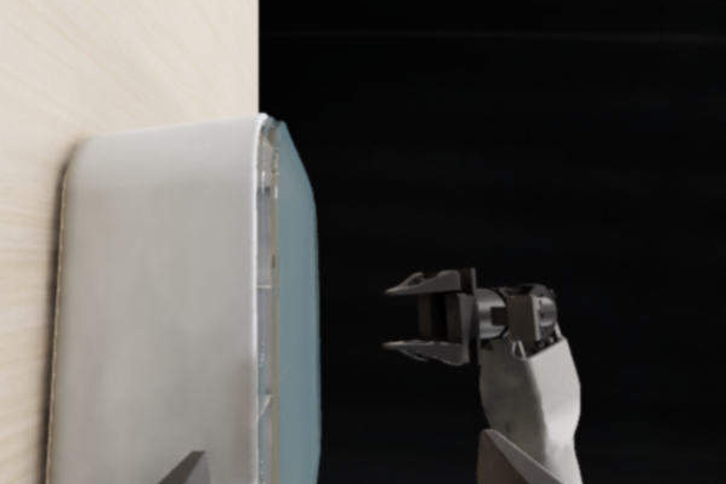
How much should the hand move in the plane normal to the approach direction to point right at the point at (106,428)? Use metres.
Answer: 0.08 m left, then 0.04 m down.
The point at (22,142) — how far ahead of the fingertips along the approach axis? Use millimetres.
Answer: 83 mm.
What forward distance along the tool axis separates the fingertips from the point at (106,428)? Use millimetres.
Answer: 54 mm.
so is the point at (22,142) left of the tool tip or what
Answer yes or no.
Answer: Yes.
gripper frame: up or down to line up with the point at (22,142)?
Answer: Up.
